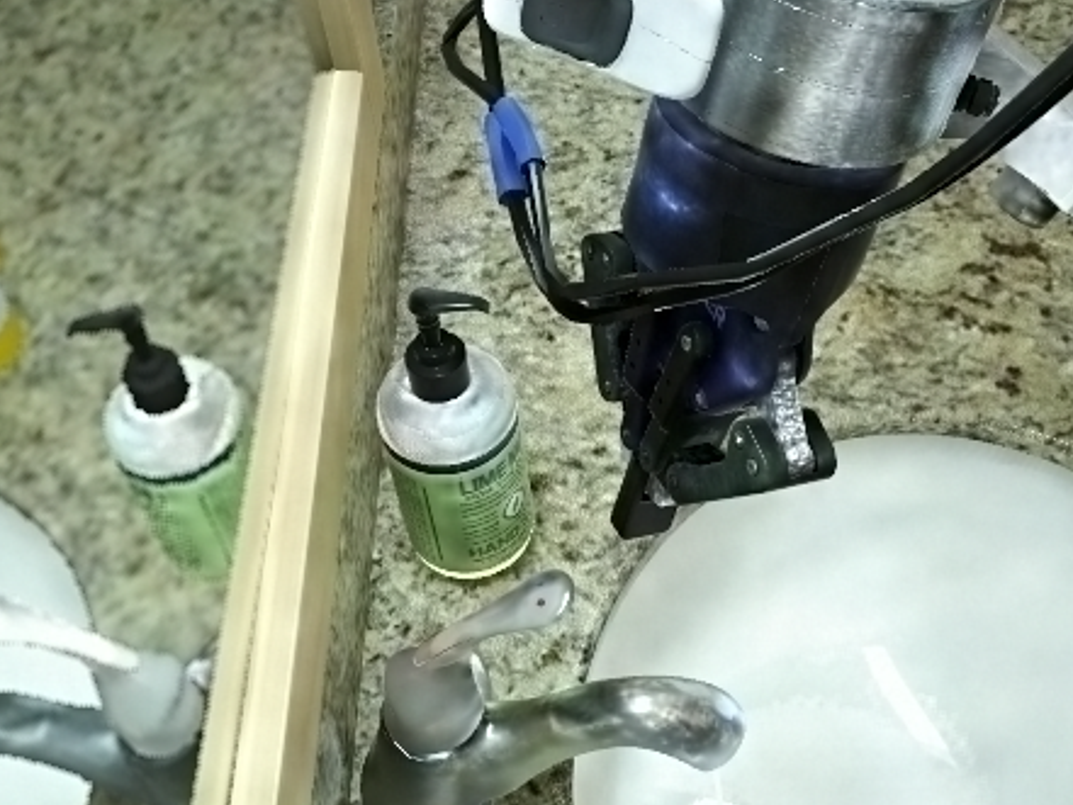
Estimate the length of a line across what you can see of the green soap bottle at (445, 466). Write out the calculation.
Actual size ~ 6.6 cm
Opposite edges: (391, 477), (524, 451)
Apparent size = sqrt((524 - 391)**2 + (477 - 451)**2) = 136 px
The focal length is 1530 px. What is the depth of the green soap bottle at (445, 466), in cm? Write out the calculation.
Distance from the camera = focal length * actual size / apparent size = 1530 * 6.6 / 136 = 74.2 cm
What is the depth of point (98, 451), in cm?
46.7
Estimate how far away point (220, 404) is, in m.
0.596
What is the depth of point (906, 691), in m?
0.881
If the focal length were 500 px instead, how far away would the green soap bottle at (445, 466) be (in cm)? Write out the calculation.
Distance from the camera = focal length * actual size / apparent size = 500 * 6.6 / 136 = 24.3 cm
